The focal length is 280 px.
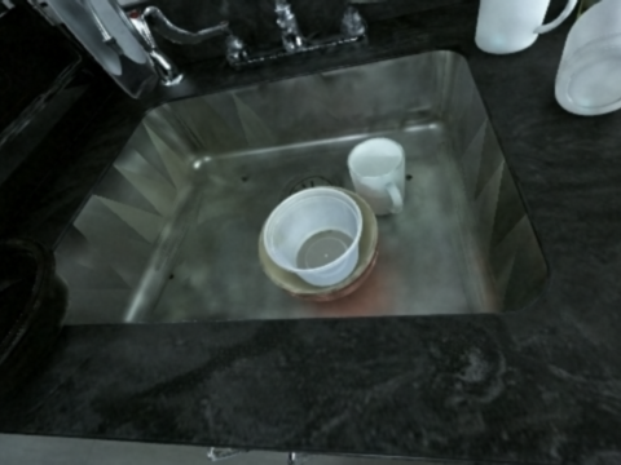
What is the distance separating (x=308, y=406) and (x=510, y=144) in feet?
0.976

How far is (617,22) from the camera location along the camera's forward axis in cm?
20.2

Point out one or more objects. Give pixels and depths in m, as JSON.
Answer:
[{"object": "small faucet", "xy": [170, 71], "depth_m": 0.541}, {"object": "chrome tap", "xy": [162, 25], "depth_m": 0.462}, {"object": "translucent plastic tub", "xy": [293, 237], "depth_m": 0.389}, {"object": "white upright mug", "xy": [514, 25], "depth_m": 0.297}]

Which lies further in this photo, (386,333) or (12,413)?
(12,413)

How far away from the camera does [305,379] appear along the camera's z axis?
20.5 centimetres

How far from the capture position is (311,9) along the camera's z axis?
47.8 centimetres

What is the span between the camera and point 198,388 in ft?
0.753

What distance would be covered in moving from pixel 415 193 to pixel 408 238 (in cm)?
8.6

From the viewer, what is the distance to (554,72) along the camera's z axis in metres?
0.285

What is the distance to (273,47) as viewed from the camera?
0.488 metres

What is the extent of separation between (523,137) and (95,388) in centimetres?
45.2

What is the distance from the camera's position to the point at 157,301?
479mm

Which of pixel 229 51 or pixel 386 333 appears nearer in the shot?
pixel 386 333

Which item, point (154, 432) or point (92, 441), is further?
point (92, 441)

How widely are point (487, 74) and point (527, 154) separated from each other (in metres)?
0.144

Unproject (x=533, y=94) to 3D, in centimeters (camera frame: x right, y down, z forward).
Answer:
(25.1, -15.4, 27.7)

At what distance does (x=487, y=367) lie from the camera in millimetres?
169

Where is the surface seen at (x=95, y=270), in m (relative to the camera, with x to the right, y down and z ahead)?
(-0.287, 0.052, 0.429)
